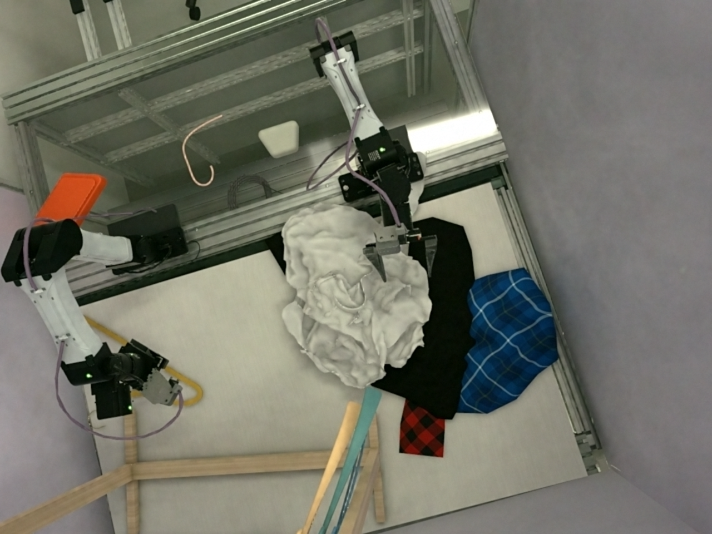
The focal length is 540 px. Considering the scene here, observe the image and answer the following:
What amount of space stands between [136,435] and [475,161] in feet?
3.498

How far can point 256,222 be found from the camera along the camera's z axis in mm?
1355

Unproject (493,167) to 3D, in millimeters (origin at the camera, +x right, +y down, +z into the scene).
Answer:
(334, -241, 1315)

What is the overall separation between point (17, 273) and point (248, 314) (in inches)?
20.94

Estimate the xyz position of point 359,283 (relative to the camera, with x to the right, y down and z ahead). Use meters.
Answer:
(0.008, 0.037, 1.196)

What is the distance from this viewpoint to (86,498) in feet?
3.671

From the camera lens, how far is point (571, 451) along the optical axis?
1.218m

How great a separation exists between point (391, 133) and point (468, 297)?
43.7cm

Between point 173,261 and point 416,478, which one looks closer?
point 416,478

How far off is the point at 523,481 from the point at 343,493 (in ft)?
1.346

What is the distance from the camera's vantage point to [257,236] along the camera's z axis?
1351 mm

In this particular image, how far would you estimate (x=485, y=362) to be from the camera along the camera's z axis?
1.214m

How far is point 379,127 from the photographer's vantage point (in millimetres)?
1035

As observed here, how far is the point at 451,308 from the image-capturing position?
1236 millimetres

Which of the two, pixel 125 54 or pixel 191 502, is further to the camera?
pixel 125 54

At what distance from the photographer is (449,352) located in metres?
1.220

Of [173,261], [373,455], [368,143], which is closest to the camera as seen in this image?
[368,143]
